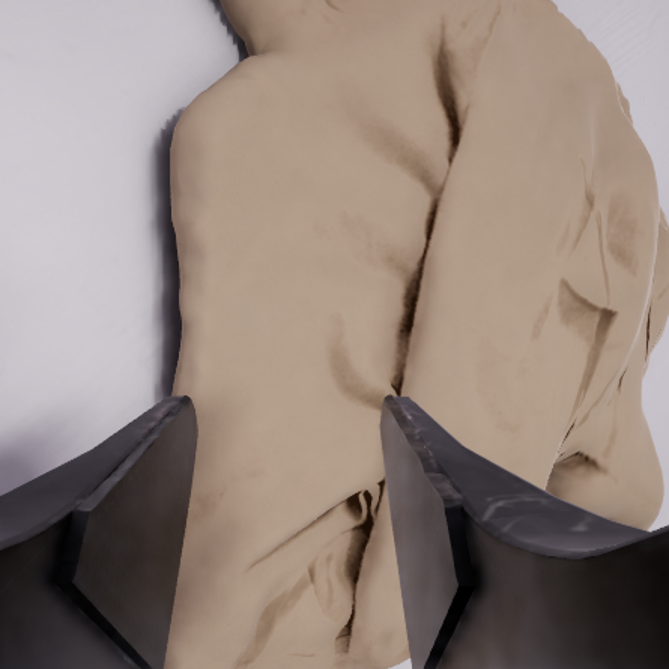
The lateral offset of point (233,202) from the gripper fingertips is 1.8 centimetres left.
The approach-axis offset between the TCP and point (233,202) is 8.9 centimetres.
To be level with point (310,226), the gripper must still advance 10.3 centimetres.
